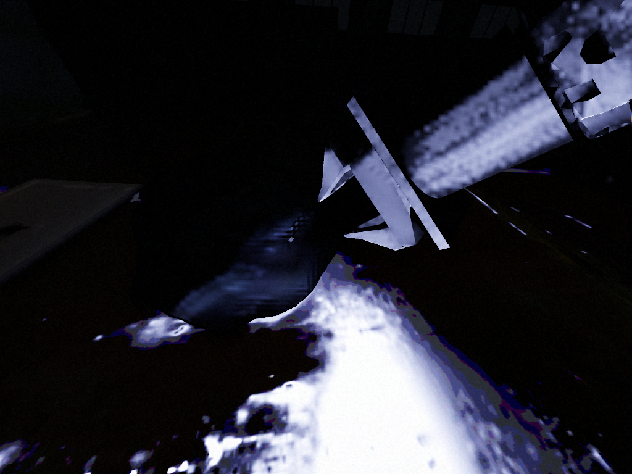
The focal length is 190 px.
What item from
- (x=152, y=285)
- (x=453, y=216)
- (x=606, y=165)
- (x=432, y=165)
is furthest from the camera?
(x=606, y=165)

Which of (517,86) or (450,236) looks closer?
(517,86)

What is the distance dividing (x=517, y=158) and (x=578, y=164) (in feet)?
3.314

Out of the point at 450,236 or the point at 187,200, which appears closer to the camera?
the point at 450,236

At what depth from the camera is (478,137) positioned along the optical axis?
8.3cm

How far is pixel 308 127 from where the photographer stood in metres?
0.428

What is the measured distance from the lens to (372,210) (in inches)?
15.71

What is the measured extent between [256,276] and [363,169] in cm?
18.7

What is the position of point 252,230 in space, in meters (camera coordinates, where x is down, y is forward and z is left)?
(-0.009, 0.254, 0.085)

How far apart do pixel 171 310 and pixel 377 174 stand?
0.929ft

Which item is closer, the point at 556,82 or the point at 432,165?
the point at 556,82

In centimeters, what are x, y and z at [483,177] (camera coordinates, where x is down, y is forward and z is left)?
(-3.1, 10.0, -8.8)

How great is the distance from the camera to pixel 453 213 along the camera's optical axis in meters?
0.126

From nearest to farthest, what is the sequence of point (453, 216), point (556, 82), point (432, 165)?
1. point (556, 82)
2. point (432, 165)
3. point (453, 216)

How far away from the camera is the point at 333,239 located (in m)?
0.319

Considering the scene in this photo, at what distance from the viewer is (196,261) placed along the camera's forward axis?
239 millimetres

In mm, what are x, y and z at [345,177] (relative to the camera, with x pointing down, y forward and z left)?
(-58, 184, -29)

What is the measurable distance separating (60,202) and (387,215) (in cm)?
70.2

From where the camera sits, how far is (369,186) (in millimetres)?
127

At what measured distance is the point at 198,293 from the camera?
0.231 meters

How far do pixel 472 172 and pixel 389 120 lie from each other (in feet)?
0.187

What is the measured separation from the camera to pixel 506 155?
3.32 inches

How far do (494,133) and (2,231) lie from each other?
2.245ft
